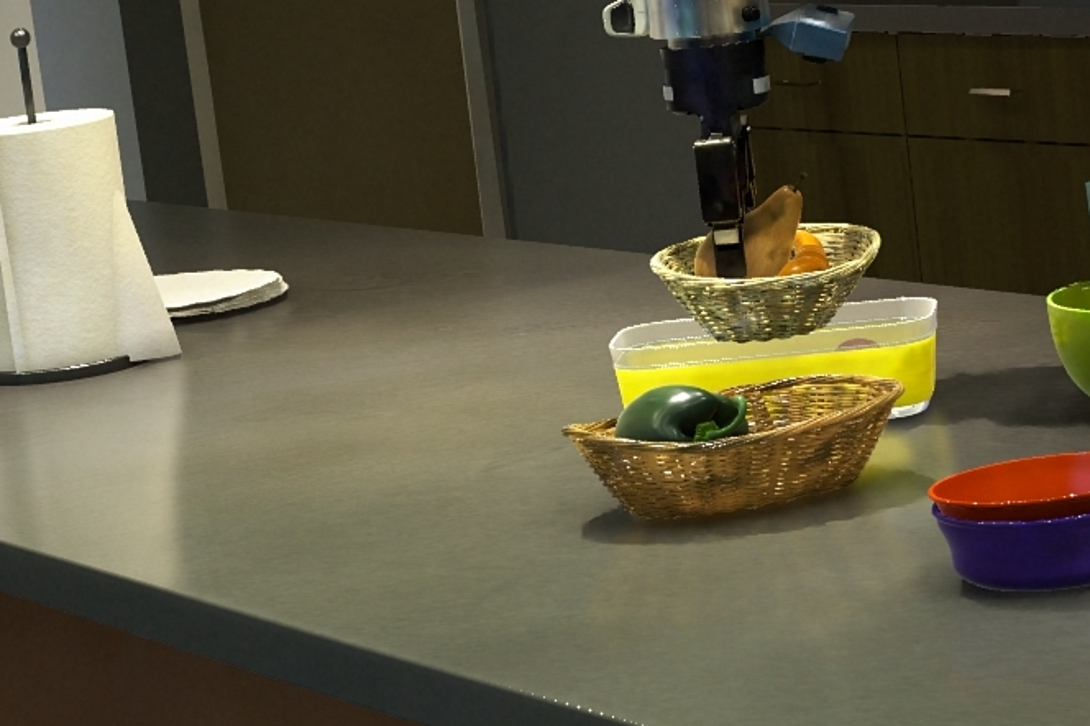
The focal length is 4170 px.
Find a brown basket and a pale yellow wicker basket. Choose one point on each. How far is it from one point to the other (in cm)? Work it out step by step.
Brown basket: at (769, 477), depth ≈ 271.4 cm
Pale yellow wicker basket: at (739, 324), depth ≈ 294.9 cm
Difference across the image ≈ 11.1 cm
Depth difference = 294.9 - 271.4 = 23.5 cm
Distance = sqrt(difference across the image^2 + depth difference^2) = sqrt(11.1^2 + 23.5^2) = 26.0 cm
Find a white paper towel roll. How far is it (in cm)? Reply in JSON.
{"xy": [53, 211], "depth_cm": 359.7}
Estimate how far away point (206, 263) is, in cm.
426.3
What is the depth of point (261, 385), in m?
3.476
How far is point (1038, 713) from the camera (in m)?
2.160
